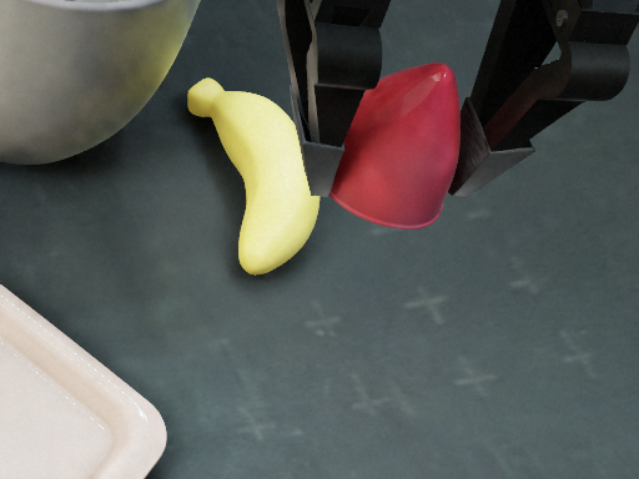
distance point (439, 313) and the yellow banana at (271, 195)
A. 37.5 cm
B. 18.0 cm
C. 8.6 cm
C.
distance point (423, 111) and point (144, 268)
A. 20.4 cm
B. 10.9 cm
A.
distance point (100, 92) and point (301, 82)
A. 29.0 cm
B. 15.6 cm
B.
distance point (247, 408) and point (296, 301)
A. 0.8 cm
B. 5.9 cm
C. 1.5 cm
D. 3.0 cm
B.
How far is the yellow banana at (271, 195) from me, looking through this camera?
A. 70.5 cm
B. 32.9 cm
A.
Which is the more faraway one, point (247, 408) or point (301, 82)?
A. point (301, 82)
B. point (247, 408)
B.
So is point (296, 301) further from the camera than 100 cm, would you say?
A. Yes
B. No
B.
